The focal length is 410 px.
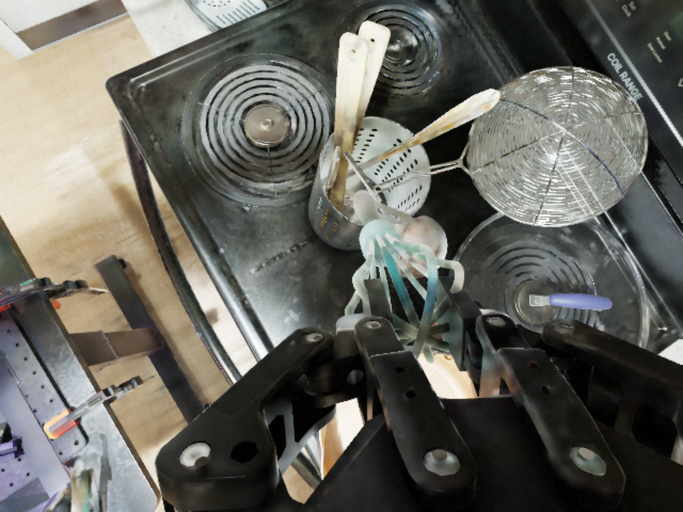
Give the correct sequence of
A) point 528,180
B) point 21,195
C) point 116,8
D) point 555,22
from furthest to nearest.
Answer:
point 116,8
point 21,195
point 555,22
point 528,180

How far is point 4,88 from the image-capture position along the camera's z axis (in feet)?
4.828

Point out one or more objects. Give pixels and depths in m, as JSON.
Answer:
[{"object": "oven door handle", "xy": [215, 346], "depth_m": 0.620}, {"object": "steel spider strainer", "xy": [522, 164], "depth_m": 0.365}, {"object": "whisk", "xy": [385, 236], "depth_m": 0.234}, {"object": "wooden spatula", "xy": [377, 47], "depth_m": 0.343}, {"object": "wooden utensil", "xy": [463, 114], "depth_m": 0.373}]

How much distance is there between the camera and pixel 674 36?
0.442 meters

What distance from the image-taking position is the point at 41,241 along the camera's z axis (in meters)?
1.410

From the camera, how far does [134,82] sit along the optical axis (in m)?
0.592

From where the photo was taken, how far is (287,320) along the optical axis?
1.877 feet

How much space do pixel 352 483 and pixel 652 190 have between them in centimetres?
65.8

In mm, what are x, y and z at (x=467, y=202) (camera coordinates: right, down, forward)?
(195, -83, 629)

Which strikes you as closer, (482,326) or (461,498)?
(461,498)

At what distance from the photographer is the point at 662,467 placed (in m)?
0.077

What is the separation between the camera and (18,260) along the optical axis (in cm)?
66.3

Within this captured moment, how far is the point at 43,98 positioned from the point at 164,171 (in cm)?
131.1

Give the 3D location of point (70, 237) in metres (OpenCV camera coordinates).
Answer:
(-0.941, -0.065, 1.423)

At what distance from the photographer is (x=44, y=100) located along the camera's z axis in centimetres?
148.1

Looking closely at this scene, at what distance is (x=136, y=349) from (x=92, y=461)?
0.506 m

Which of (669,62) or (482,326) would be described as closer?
(482,326)

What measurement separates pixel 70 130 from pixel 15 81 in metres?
0.270
